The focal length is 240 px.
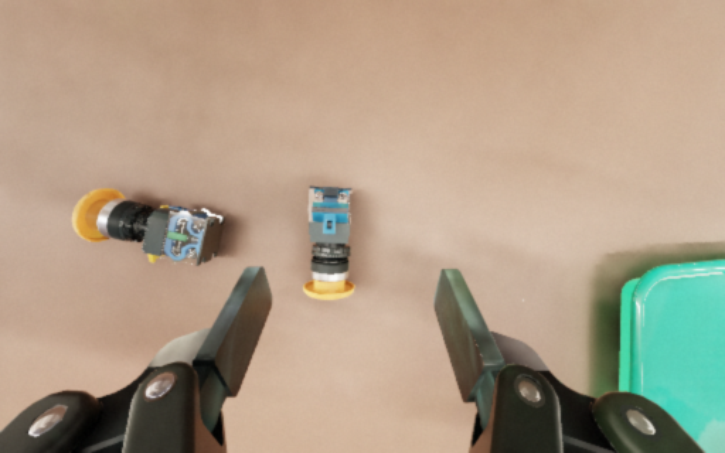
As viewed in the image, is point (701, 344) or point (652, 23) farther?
point (701, 344)

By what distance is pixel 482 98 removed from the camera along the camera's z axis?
0.653 feet

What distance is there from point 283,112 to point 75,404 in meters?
0.190

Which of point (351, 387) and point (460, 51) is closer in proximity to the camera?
point (460, 51)

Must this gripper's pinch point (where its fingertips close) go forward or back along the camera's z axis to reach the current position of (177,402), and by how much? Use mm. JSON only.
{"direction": "back", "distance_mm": 53}

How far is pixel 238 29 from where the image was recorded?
185mm

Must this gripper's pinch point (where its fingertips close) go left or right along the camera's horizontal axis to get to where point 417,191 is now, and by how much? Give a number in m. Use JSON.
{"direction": "right", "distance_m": 0.050}

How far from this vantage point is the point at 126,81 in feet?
0.603

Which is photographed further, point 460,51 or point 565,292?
point 565,292

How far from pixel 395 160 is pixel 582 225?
0.575 ft

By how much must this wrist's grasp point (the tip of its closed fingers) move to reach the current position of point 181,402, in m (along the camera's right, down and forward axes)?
(-0.034, 0.018, -0.053)

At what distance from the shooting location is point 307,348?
0.211 m

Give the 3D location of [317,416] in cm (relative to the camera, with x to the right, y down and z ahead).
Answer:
(-4.0, 17.0, 21.8)

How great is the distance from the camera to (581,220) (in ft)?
0.700

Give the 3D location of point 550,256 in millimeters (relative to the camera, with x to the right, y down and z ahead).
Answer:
(166, 27, 215)

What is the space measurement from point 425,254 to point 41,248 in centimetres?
30.8

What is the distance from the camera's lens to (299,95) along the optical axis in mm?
191

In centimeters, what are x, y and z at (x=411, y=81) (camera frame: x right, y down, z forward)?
(3.9, -11.6, 19.5)

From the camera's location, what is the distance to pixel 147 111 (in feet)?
0.612

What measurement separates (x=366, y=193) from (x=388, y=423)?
21.0 cm

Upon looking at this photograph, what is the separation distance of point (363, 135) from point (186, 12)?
159 mm

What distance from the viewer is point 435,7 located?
0.191m

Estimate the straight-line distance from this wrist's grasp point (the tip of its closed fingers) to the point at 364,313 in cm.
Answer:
12.0

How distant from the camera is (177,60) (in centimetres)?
18.4

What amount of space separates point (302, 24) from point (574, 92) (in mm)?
227
